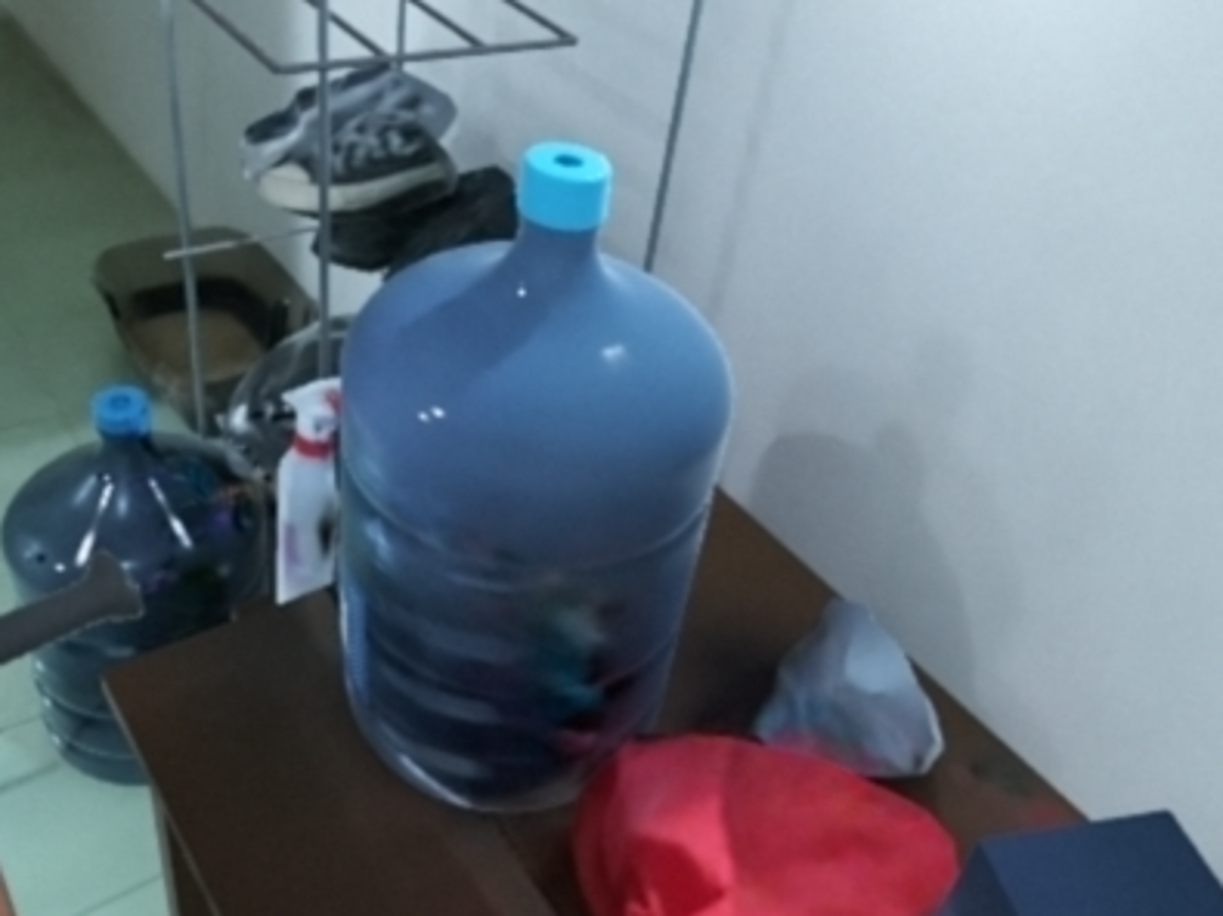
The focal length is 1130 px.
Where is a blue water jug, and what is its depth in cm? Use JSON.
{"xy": [549, 410], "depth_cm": 69.3}
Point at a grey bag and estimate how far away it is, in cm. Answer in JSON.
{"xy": [871, 731], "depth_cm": 94.6}
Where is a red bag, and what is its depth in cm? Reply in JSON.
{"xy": [794, 905], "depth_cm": 76.8}
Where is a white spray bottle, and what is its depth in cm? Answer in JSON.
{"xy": [304, 533], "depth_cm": 104.1}
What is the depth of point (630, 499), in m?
0.72
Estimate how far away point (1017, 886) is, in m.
0.69
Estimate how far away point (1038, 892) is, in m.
0.69
